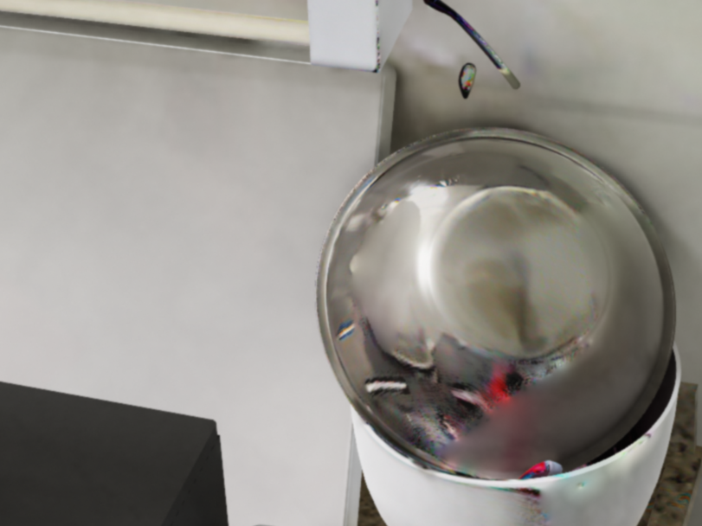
[request] Estimate the camera's range to the surface at (22, 255).
[reply] Approximately 218 centimetres
[request] How far does the steel mixing bowl at (555, 304) lie from the point of view of this shot?
[reply] Approximately 197 centimetres
[request] The surface at (478, 259) — depth?
[reply] Approximately 197 centimetres
[request] Depth reading at the surface at (284, 152)?
[reply] Approximately 211 centimetres
[request] Along the viewing direction, how far away is the surface at (332, 349)?
[reply] Approximately 203 centimetres
[request] Depth of the surface at (628, 203) from the viewer?
[reply] Approximately 208 centimetres
